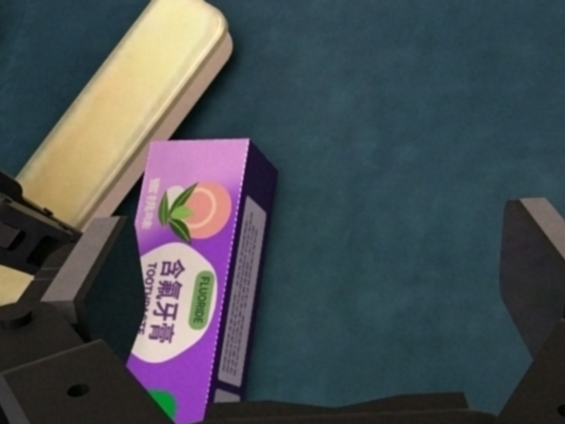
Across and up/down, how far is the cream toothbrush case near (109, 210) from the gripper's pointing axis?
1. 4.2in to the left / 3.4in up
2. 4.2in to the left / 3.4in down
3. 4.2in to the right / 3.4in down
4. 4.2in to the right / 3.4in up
2

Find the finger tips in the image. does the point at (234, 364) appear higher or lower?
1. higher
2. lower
2

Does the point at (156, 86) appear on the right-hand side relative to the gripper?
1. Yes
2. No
2

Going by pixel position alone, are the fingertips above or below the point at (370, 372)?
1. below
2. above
2

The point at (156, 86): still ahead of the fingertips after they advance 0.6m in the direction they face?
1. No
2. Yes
1

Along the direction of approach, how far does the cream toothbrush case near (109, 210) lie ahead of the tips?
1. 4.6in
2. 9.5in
2

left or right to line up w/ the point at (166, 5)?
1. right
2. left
2

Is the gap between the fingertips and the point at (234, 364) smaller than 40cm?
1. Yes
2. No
1

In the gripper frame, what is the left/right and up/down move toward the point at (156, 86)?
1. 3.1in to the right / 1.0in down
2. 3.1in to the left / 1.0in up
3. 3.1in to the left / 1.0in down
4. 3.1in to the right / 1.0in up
3

